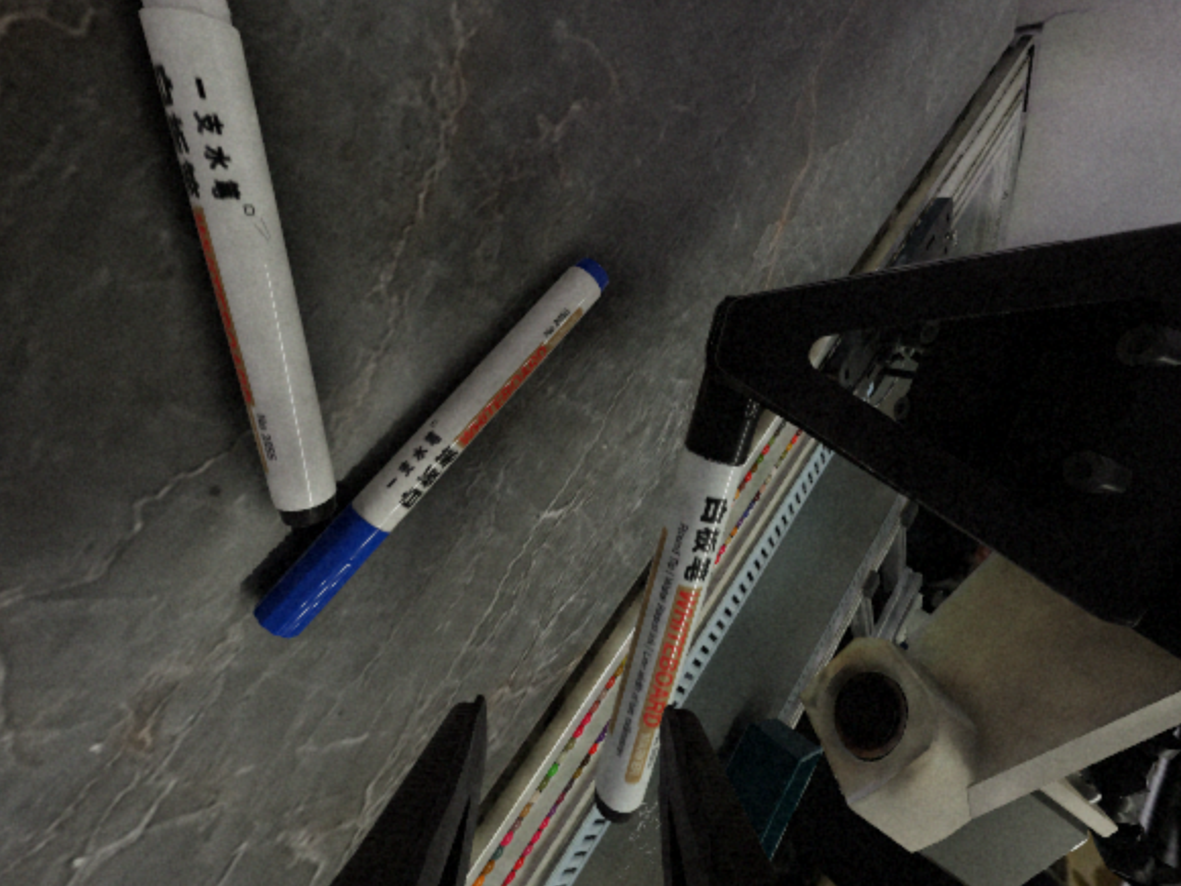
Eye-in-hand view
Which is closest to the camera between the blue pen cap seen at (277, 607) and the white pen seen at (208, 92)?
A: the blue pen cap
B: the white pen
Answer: B
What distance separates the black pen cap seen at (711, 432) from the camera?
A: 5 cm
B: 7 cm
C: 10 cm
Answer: C
